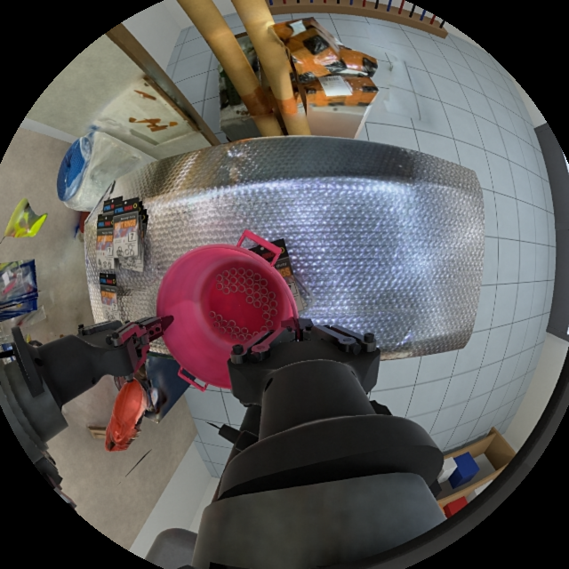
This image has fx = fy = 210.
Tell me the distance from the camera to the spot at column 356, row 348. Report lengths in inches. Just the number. 4.4
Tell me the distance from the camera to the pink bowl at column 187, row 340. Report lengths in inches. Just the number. 10.2
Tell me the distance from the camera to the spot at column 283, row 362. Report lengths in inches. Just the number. 4.5
